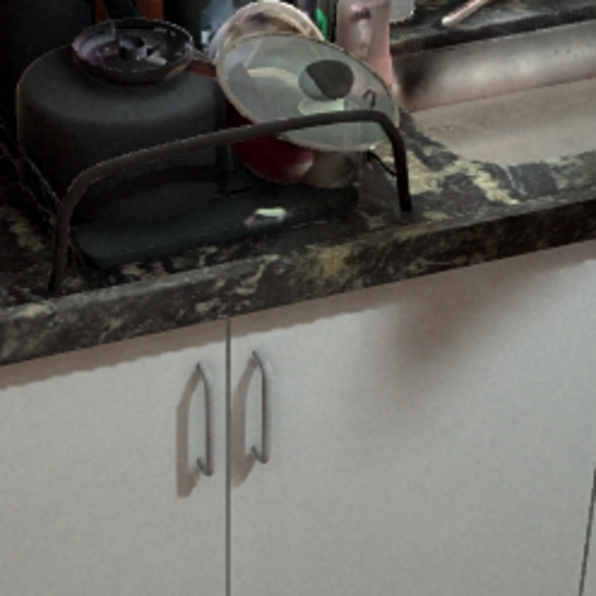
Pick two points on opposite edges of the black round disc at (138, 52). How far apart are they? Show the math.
True size ≈ 12.2 cm
Edge pixels: (72, 52), (192, 52)
Size in the image = 192 - 72 = 120 px
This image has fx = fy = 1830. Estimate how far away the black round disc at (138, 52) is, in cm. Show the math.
Distance = focal length × true size / size in the image = 1830 × 12.2 / 120 = 186.1 cm
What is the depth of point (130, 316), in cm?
172.5
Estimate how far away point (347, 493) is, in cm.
197.8
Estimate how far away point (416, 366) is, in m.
1.921
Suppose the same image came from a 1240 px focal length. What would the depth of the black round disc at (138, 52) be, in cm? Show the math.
Distance = focal length × true size / size in the image = 1240 × 12.2 / 120 = 126.1 cm
